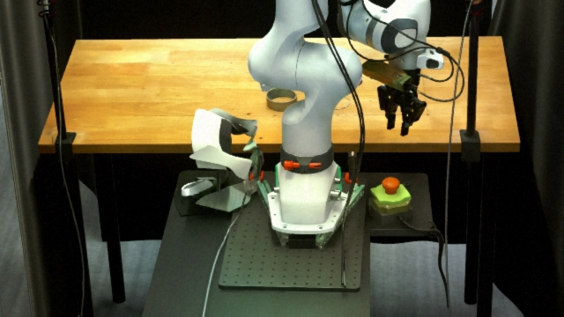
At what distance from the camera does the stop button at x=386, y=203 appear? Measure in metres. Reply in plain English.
About 3.51 meters.
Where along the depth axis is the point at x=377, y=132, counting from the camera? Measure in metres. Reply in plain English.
I'd say 3.87 meters.
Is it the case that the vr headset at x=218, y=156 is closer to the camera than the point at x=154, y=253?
yes
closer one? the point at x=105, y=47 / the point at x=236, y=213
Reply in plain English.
The point at x=236, y=213 is nearer.
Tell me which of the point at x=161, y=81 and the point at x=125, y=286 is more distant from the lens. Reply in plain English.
The point at x=125, y=286 is further.
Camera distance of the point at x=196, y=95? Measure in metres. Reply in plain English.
It's about 4.07 meters away.
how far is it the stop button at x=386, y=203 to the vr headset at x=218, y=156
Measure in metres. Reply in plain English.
About 0.40 meters.
